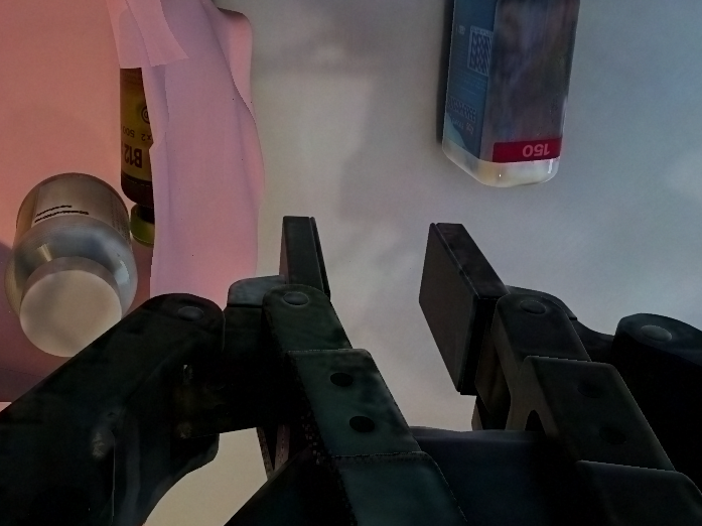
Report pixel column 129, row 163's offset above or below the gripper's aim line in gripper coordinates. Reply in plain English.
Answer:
The gripper's vertical error to pixel column 129, row 163, expressed in its own frame, is 0.030 meters down.
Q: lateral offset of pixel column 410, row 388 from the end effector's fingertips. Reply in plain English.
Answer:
Centering the tool tip on pixel column 410, row 388 calls for a sideways translation of 0.075 meters to the right.
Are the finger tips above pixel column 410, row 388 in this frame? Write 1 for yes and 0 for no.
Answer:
1.
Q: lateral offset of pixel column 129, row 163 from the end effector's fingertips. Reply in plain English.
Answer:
Centering the tool tip on pixel column 129, row 163 calls for a sideways translation of 0.081 meters to the left.
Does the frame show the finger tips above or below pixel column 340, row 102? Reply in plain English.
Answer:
In the frame, the finger tips are below pixel column 340, row 102.
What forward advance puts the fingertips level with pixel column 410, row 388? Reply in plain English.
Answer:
The fingertips would draw even with pixel column 410, row 388 after a forward move of 0.233 meters.
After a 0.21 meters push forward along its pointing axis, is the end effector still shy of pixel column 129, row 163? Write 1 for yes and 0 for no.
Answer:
0
